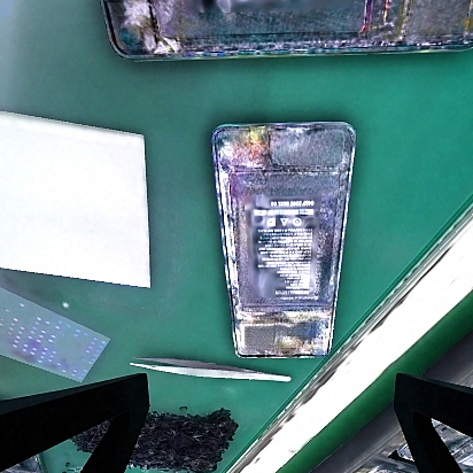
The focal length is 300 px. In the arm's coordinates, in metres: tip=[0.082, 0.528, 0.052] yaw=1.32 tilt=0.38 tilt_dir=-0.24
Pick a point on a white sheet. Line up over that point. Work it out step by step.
White sheet: pixel (8, 180)
Where the gripper would land: (271, 260)
Gap right in the picture ~ -0.148 m
Gap up in the picture ~ 0.049 m
Picture right, in the arm's axes = (cos(yaw), sin(yaw)) = (cos(1.32), sin(1.32)) = (0.248, 0.969)
Picture up, in the arm's axes = (-sin(yaw), cos(yaw)) = (-0.969, 0.248)
Move = gap right * picture right + gap up * picture up = -0.148 * (0.248, 0.969) + 0.049 * (-0.969, 0.248) = (-0.084, -0.131) m
Target = tip + move = (0.082, 0.528) + (-0.084, -0.131) = (-0.002, 0.397) m
Distance to move = sqrt((-0.084)**2 + (-0.131)**2) = 0.156 m
Lined up before the move (within 0.02 m)? 0.156 >= 0.02, so no
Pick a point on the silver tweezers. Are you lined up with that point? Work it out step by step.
Silver tweezers: pixel (229, 372)
Where the gripper would land: (271, 260)
Gap right in the picture ~ -0.035 m
Gap up in the picture ~ -0.104 m
Picture right, in the arm's axes = (cos(yaw), sin(yaw)) = (cos(1.32), sin(1.32)) = (0.248, 0.969)
Picture up, in the arm's axes = (-sin(yaw), cos(yaw)) = (-0.969, 0.248)
Move = gap right * picture right + gap up * picture up = -0.035 * (0.248, 0.969) + (-0.104) * (-0.969, 0.248) = (0.092, -0.060) m
Target = tip + move = (0.082, 0.528) + (0.092, -0.060) = (0.174, 0.468) m
Distance to move = sqrt(0.092**2 + (-0.060)**2) = 0.110 m
Lined up (within 0.02 m)? 0.110 >= 0.02, so no
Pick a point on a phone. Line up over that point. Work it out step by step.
Phone: pixel (302, 172)
Where the gripper would land: (271, 260)
Gap right in the picture ~ 0.017 m
Gap up in the picture ~ 0.054 m
Picture right, in the arm's axes = (cos(yaw), sin(yaw)) = (cos(1.32), sin(1.32)) = (0.248, 0.969)
Picture up, in the arm's axes = (-sin(yaw), cos(yaw)) = (-0.969, 0.248)
Move = gap right * picture right + gap up * picture up = 0.017 * (0.248, 0.969) + 0.054 * (-0.969, 0.248) = (-0.048, 0.030) m
Target = tip + move = (0.082, 0.528) + (-0.048, 0.030) = (0.034, 0.558) m
Distance to move = sqrt((-0.048)**2 + 0.030**2) = 0.057 m
Lined up before the move (within 0.02 m)? 0.057 >= 0.02, so no
